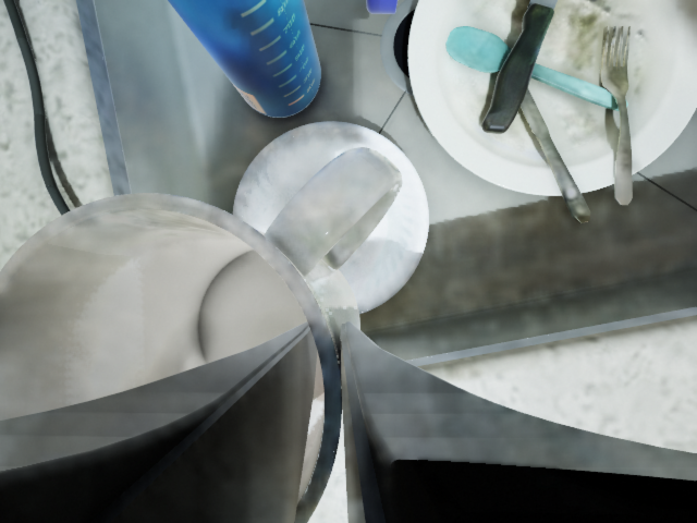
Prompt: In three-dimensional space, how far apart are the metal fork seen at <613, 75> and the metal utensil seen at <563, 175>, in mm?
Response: ~121 millimeters

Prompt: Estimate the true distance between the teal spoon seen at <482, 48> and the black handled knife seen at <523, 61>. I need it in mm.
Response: ~43 millimeters

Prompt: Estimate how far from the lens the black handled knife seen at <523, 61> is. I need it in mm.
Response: ~320 millimeters

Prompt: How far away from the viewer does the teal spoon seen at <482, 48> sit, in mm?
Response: ~340 millimeters

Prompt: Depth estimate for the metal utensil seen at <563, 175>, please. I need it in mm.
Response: ~317 millimeters

